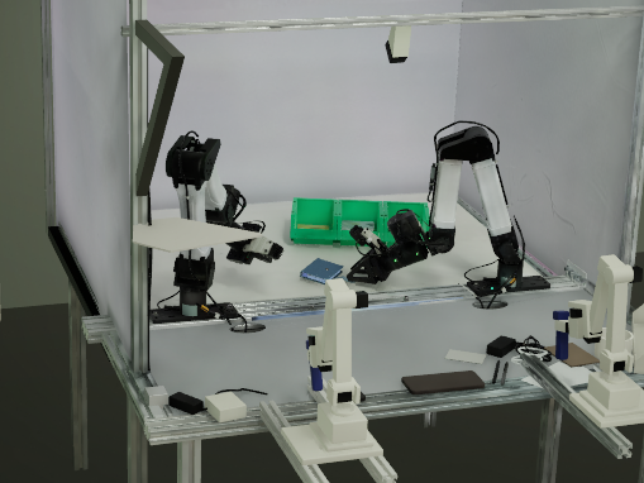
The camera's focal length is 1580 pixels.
The distance from the black charger at 505,344 to the flat dark case at 427,385 is 0.3 metres.
Measured in 3D, the distance from the small white box at 222,406 to the green bin at 311,215 is 1.2 metres.
In this image, the depth of the small white box at 222,406 is roughly 3.2 metres.
Straight-line distance, the spot at 218,382 to the spot at 443,197: 0.8 metres.
From the lens, the green bin at 311,215 is about 4.3 metres away.
The range from the camera to the black charger at 505,344 is 3.5 metres.
